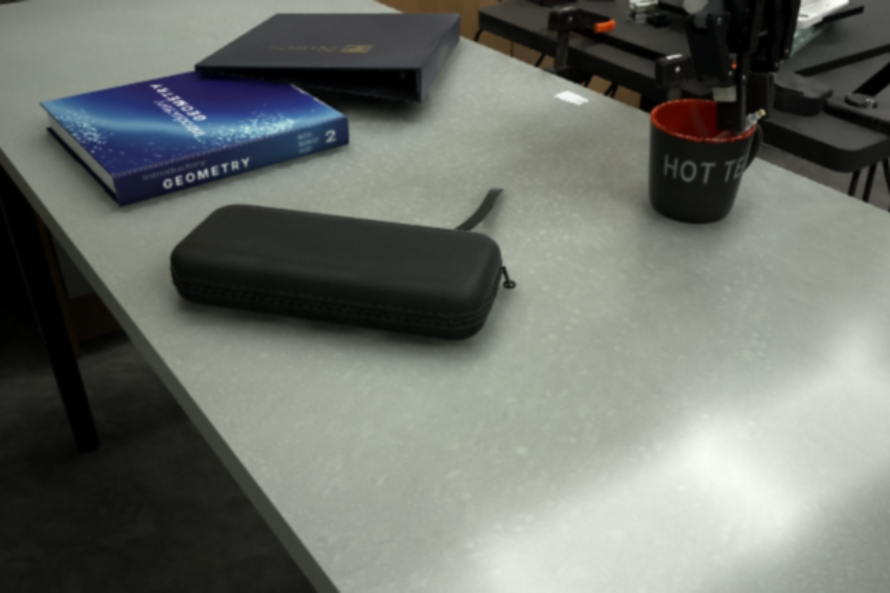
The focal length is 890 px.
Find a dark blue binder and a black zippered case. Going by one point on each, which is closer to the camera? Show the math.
Dark blue binder: at (359, 44), depth ≈ 103.3 cm
Black zippered case: at (357, 291), depth ≈ 60.7 cm
Depths: 60.7 < 103.3
Closer: black zippered case
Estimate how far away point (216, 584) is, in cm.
134.4
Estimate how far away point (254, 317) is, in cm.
64.6
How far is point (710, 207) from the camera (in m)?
0.761
